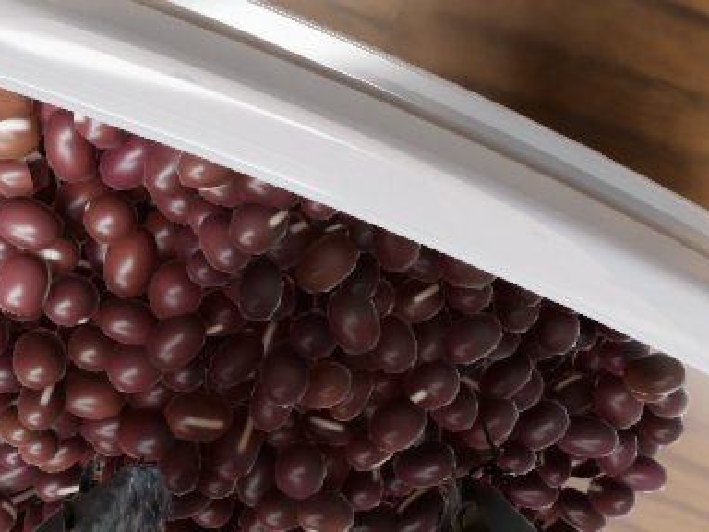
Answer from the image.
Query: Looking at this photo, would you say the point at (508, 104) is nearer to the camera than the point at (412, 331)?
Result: No
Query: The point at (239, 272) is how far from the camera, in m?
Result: 0.095 m
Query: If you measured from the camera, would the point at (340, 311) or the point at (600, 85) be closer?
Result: The point at (340, 311)
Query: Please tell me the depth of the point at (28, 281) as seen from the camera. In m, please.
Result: 0.088 m
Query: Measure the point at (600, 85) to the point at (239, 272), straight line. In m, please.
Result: 0.071 m
